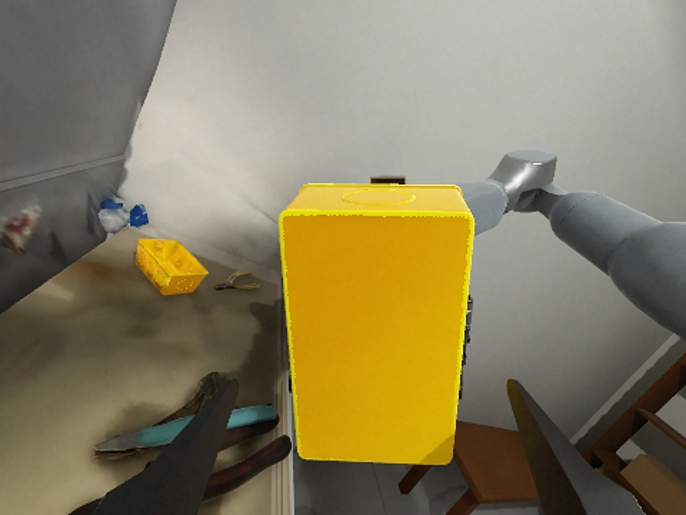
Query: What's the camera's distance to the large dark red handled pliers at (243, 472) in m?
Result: 0.312 m.
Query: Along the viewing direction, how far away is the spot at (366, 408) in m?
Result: 0.097 m.
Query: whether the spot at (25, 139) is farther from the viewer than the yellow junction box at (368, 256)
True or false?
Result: True.
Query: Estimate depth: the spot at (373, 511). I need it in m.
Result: 1.231 m.
